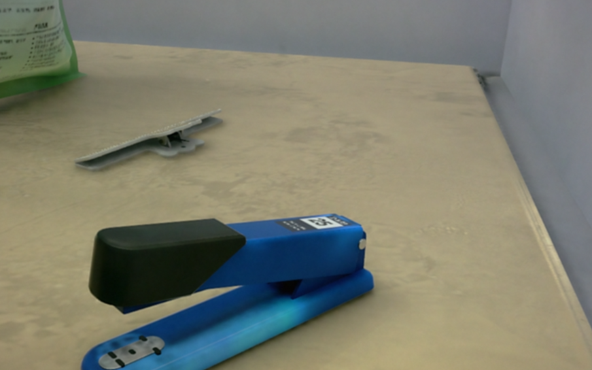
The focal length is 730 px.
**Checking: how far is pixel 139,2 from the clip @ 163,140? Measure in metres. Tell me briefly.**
Estimated: 0.429 meters.

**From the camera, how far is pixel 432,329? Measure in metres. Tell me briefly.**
Roughly 0.350 meters from the viewpoint.

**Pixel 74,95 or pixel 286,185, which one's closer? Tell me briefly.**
Pixel 286,185 is closer.

